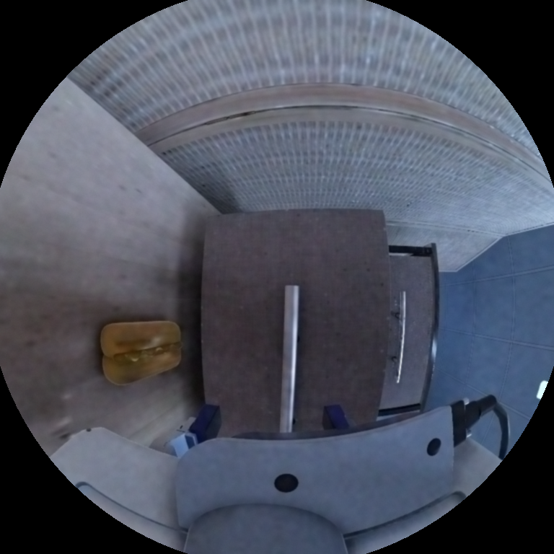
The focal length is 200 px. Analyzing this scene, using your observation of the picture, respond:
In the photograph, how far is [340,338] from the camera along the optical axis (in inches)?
7.15

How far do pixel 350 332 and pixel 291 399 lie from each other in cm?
8.4

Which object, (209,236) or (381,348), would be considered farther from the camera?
(209,236)

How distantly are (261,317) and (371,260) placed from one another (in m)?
0.12

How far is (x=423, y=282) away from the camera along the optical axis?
370 mm

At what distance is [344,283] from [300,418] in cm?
15.2

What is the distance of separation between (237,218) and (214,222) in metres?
0.03

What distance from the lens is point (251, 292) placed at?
0.20 metres

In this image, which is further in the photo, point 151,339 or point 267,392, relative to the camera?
point 267,392

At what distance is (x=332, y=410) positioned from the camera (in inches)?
4.39

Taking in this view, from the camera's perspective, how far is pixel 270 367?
190 mm

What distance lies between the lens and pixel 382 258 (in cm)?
18.2

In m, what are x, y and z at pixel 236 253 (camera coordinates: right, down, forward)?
(-0.042, -0.025, 0.208)

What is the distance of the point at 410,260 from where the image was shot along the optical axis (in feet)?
1.25

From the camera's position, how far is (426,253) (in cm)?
37.9

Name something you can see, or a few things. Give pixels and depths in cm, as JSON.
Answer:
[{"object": "hot dog toy", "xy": [133, 361], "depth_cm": 12.0}]

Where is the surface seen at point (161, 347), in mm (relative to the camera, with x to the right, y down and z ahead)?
(-105, 64, 154)

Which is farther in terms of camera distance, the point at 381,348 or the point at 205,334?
the point at 205,334
